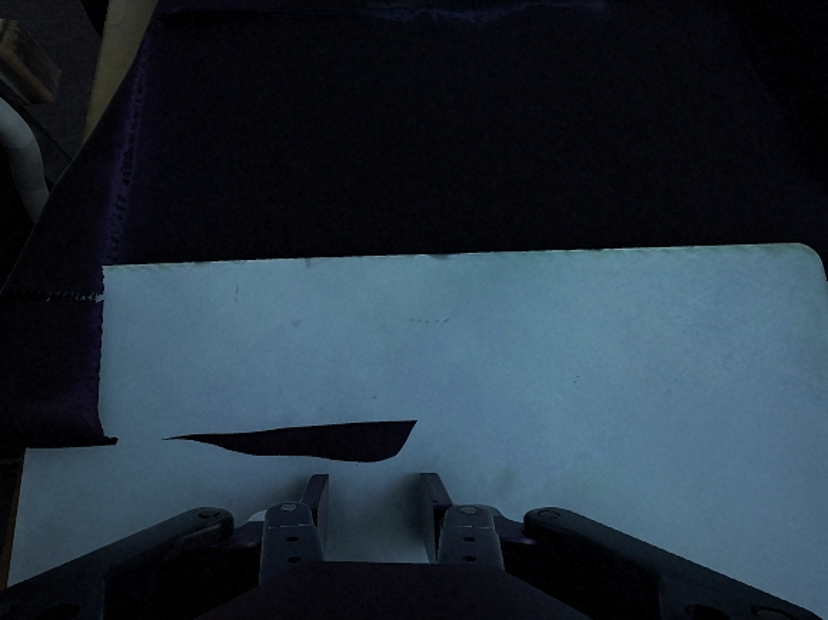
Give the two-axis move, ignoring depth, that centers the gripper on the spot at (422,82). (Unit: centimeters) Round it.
right by 2 cm; up by 18 cm
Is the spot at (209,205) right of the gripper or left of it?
left
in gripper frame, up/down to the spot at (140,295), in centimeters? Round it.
up by 7 cm
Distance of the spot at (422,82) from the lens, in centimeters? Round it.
about 23 cm
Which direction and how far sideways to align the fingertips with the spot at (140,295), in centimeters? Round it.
left by 9 cm
